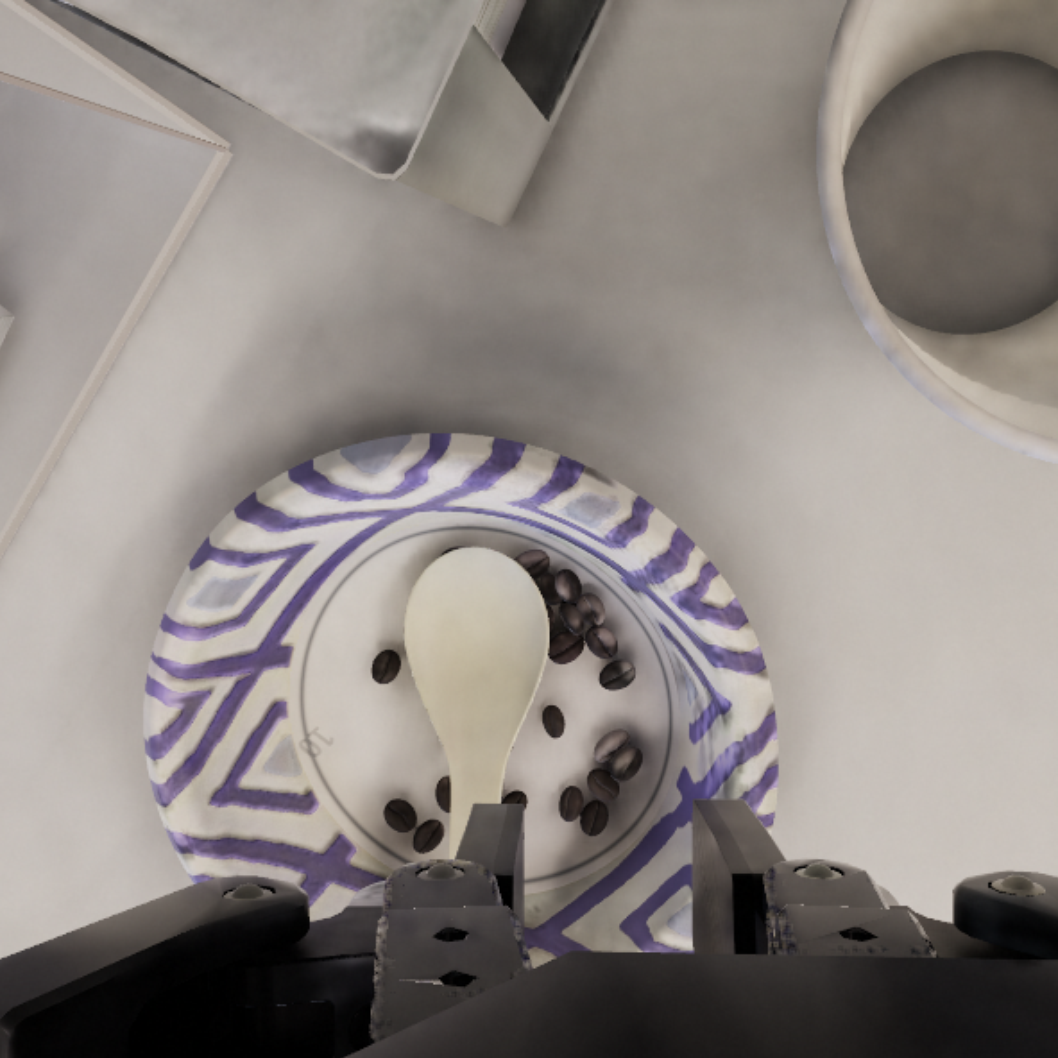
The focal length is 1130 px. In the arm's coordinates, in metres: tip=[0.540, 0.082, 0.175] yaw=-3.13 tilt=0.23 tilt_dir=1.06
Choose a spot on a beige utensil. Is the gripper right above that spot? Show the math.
Beige utensil: at (469, 597)
Going straight down, the gripper lands at: (643, 633)
Offset right in the image ≈ -0.043 m
Offset up in the image ≈ 0.008 m
Image right, in the arm's axes = (cos(yaw), sin(yaw)) = (cos(-3.13), sin(-3.13)) = (-1.000, -0.012)
Image up, in the arm's axes = (-sin(yaw), cos(yaw)) = (0.012, -1.000)
Move = offset right * image right + offset up * image up = -0.043 * (-1.000, -0.012) + 0.008 * (0.012, -1.000) = (0.043, -0.007) m
Target = tip + move = (0.540, 0.082) + (0.043, -0.007) = (0.583, 0.075) m
Distance to move = sqrt(0.043^2 + (-0.007)^2) = 0.044 m
Lined up (within 0.02 m)? 0.044 >= 0.02, so no
